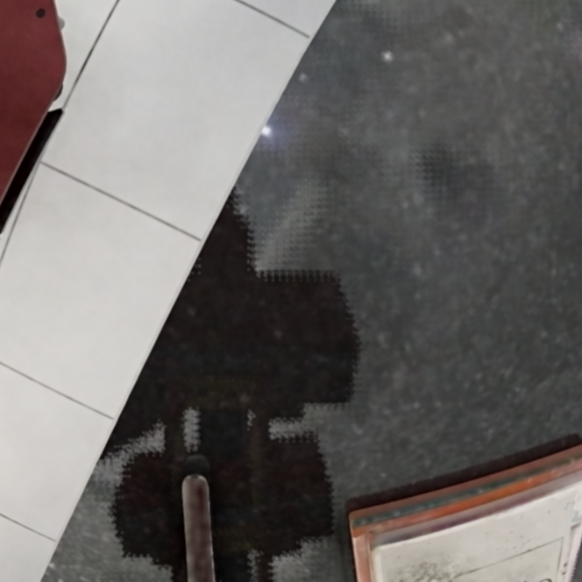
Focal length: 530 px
Not the pixel distance, the real one: how far is the spot at (5, 166) from the spot at (524, 519) (inches)?
=> Somewhere around 26 inches.
Not the pixel distance, the real one: how far is the spot at (551, 493) from the spot at (24, 17) (inches)?
=> Somewhere around 28 inches.
Not the pixel distance, the real one: how far is the spot at (512, 519) from the spot at (3, 159) (inches)?
=> Somewhere around 26 inches.
